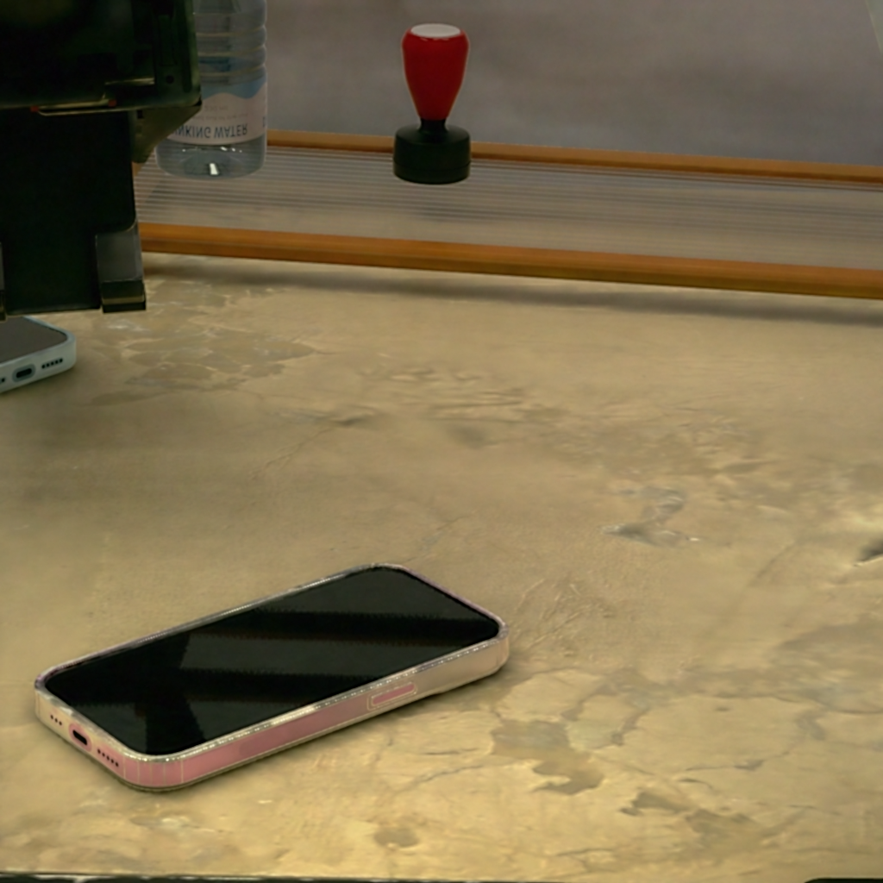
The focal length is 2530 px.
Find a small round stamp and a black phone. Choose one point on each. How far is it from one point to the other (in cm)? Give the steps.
Small round stamp: at (438, 90), depth: about 127.8 cm
Black phone: at (112, 704), depth: about 79.7 cm
Offset in the image plane: about 27.9 cm
Depth offset = 127.8 - 79.7 = 48.1 cm
Distance = sqrt(offset in the image plane^2 + depth offset^2) = sqrt(27.9^2 + 48.1^2) = 55.6 cm
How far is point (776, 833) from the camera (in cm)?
75.8
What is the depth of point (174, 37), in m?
0.922
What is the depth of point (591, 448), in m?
1.032
